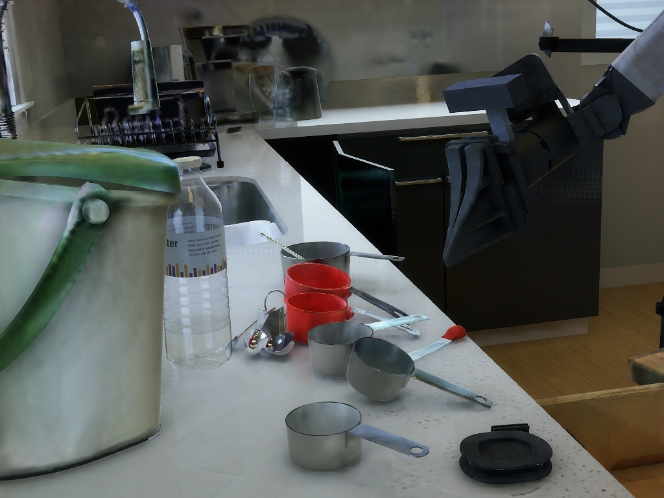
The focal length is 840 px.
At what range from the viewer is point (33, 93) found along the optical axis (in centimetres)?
239.7

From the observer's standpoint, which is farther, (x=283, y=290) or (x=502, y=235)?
(x=283, y=290)

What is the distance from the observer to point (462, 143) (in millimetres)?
858

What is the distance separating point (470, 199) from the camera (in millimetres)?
839

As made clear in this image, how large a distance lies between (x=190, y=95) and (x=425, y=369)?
1.690m

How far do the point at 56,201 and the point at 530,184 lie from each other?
50.3 cm

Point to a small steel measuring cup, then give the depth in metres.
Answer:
[311,425], 0.643 metres

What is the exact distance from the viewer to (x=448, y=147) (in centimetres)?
86.2

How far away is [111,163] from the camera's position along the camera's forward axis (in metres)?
0.568

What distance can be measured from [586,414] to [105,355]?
0.494 m

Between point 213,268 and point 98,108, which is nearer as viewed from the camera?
point 213,268

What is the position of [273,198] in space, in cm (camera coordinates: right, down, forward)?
(-11.3, -9.8, 161.9)

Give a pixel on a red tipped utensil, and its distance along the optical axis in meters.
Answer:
(452, 336), 0.832 meters

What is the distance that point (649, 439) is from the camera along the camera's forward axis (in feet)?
2.863

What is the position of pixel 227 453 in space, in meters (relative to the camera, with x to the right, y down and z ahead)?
(-0.078, 0.154, 0.632)

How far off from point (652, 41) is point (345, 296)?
40.6 cm

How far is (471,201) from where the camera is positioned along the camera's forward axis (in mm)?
837

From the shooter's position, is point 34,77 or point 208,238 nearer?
point 208,238

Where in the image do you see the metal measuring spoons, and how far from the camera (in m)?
(277, 331), 0.851 m

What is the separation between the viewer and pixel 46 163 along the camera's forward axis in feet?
1.788

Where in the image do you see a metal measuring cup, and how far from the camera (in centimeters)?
(323, 340), 80.0 centimeters
